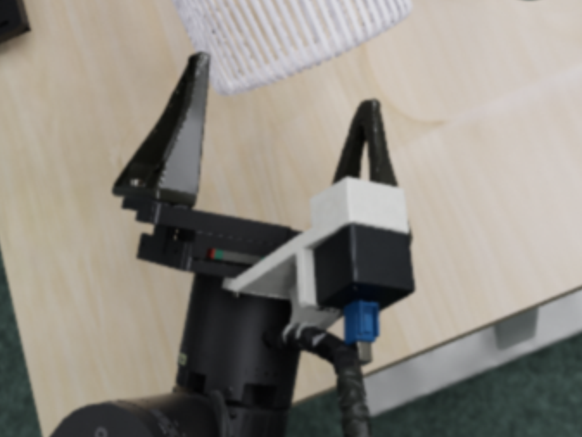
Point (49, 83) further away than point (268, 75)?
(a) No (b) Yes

b

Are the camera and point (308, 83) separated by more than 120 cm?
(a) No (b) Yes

a

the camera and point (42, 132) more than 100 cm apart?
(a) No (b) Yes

a

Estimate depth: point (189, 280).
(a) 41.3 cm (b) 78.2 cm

b

